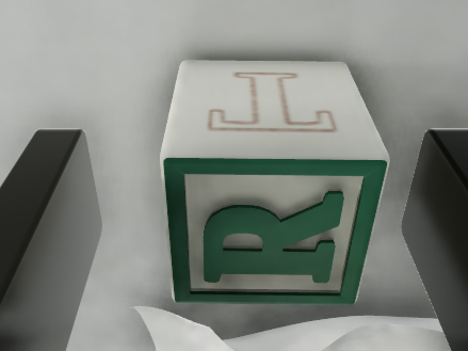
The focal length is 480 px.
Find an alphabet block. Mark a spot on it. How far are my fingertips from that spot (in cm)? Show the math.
Where the fingertips would meet: pixel (253, 165), depth: about 8.2 cm
Alphabet block: pixel (268, 225), depth: about 6.8 cm
Ahead = object depth - fingertip depth = 6.8 - 8.2 = -1.4 cm
Right of the fingertips: about 0.1 cm
Down from the fingertips: about 0.8 cm
Distance = sqrt(ahead^2 + right^2 + down^2) = sqrt((-1.4)^2 + 0.1^2 + 0.8^2) = 1.6 cm
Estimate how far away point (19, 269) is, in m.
0.050
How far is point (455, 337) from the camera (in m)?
0.064
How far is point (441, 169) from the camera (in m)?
0.068
